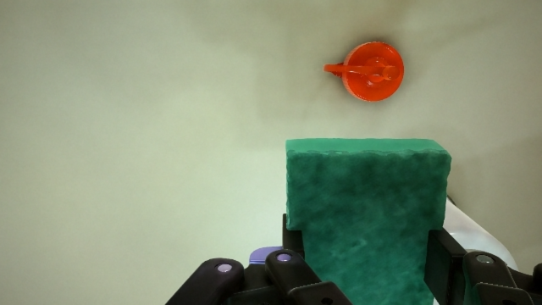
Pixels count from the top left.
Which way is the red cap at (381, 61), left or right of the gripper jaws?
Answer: My answer: right.
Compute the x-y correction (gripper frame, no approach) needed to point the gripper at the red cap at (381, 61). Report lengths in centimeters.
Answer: You'd move 3.9 centimeters right and 7.3 centimeters up.
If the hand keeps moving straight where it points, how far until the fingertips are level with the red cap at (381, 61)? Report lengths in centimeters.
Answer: Approximately 11.9 centimeters.
